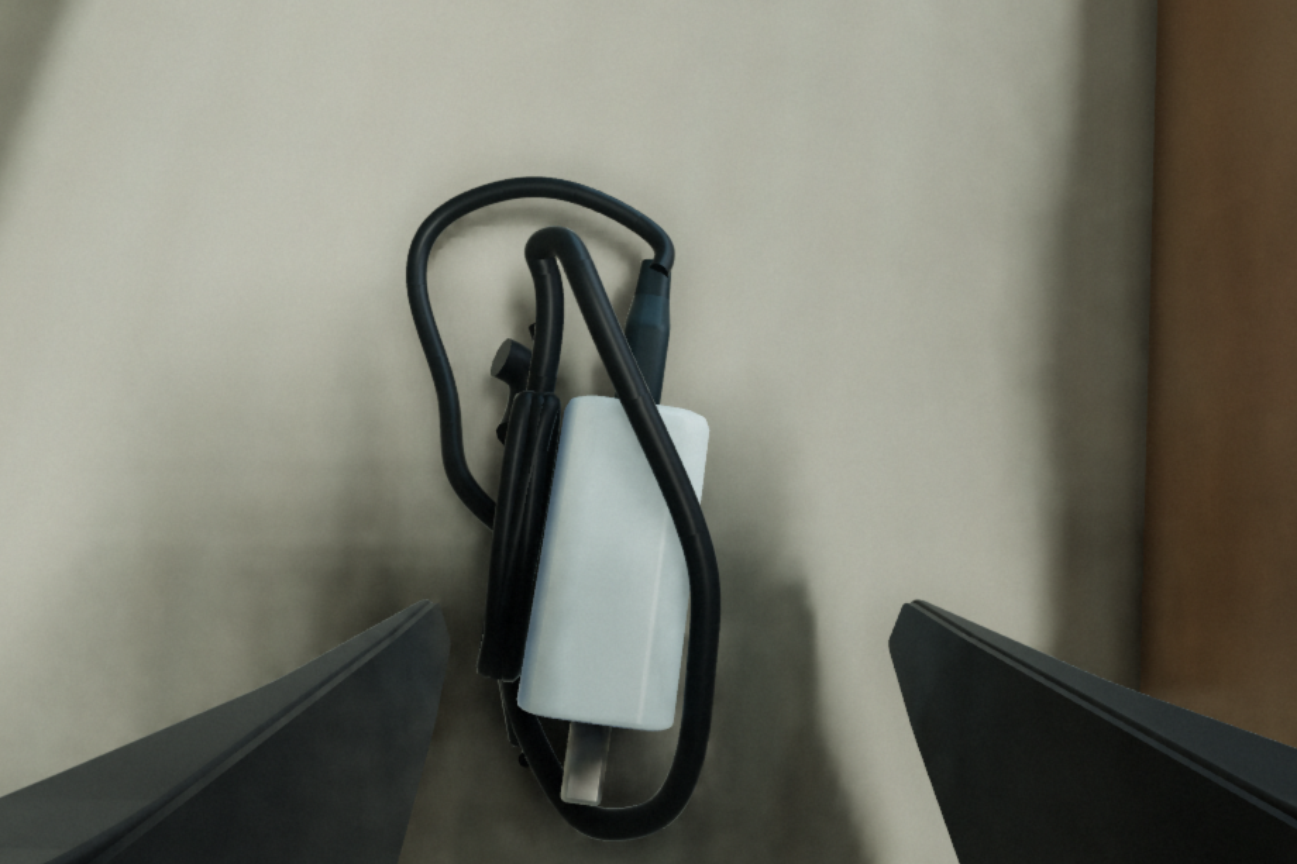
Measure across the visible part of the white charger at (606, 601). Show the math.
Real span ≈ 2.3 cm
Edge pixels: (534, 590), (686, 615)
Span in pixels = sqrt((686 - 534)^2 + (615 - 590)^2) = 154 px
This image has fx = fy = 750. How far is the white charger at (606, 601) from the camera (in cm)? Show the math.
Distance from the camera = focal length * real span / span in pixels = 750 * 2.3 / 154 = 11.2 cm
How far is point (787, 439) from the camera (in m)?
0.152
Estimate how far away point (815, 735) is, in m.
0.141
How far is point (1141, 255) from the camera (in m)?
0.165
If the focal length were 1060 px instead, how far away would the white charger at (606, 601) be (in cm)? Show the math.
Distance from the camera = focal length * real span / span in pixels = 1060 * 2.3 / 154 = 15.8 cm
